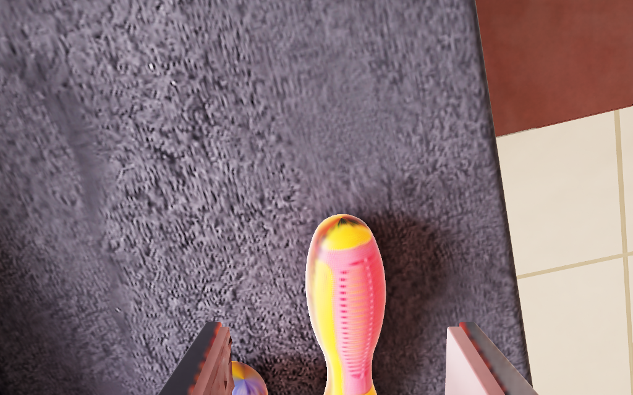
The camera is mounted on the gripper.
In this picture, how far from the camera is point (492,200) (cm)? 20.1 centimetres
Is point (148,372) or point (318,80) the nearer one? point (318,80)
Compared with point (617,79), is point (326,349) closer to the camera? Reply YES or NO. YES
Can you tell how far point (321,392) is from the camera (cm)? 23.8 centimetres
